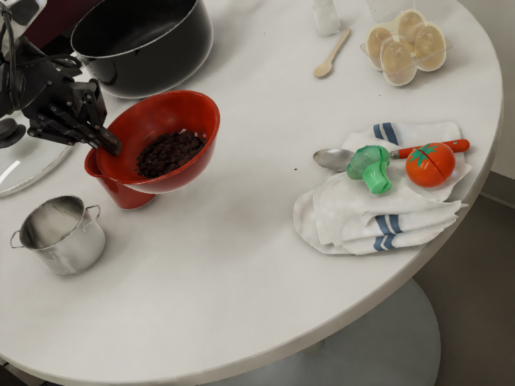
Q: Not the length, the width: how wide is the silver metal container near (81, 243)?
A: 113mm
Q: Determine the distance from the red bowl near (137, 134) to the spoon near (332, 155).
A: 260mm
